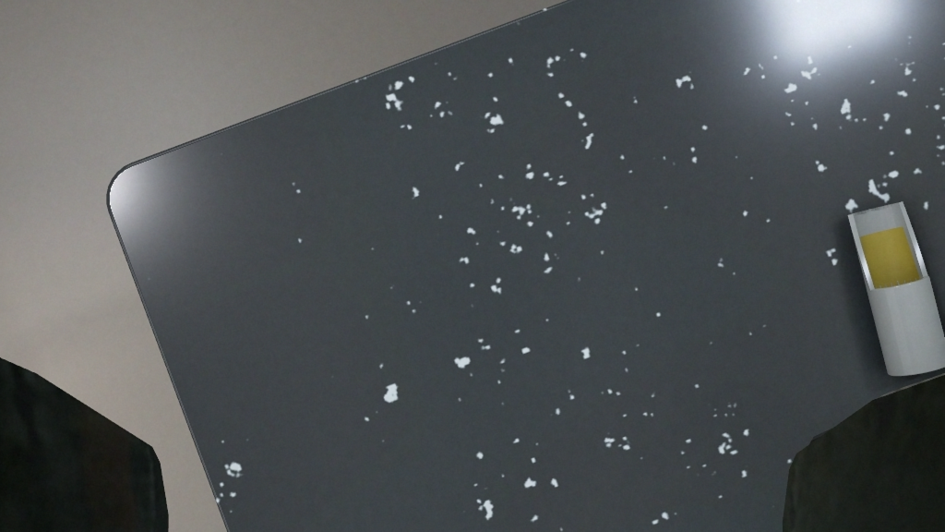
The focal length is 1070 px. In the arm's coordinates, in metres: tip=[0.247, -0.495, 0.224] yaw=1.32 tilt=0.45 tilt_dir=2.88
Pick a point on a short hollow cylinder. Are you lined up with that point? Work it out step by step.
Short hollow cylinder: pixel (904, 296)
Going straight down, the gripper lands at: (466, 310)
Gap right in the image ≈ 0.149 m
Gap up in the image ≈ 0.005 m
Image right, in the arm's axes = (cos(yaw), sin(yaw)) = (cos(1.32), sin(1.32)) = (0.248, 0.969)
Image up, in the arm's axes = (-sin(yaw), cos(yaw)) = (-0.969, 0.248)
Move = gap right · image right + gap up · image up = 0.149 · (0.248, 0.969) + 0.005 · (-0.969, 0.248) = (0.032, 0.146) m
New position = tip + move = (0.247, -0.495) + (0.032, 0.146) = (0.279, -0.349) m
Length of the move = √(0.032² + 0.146²) = 0.149 m
Lined up (within 0.02 m)? 0.149 ≥ 0.02, so no
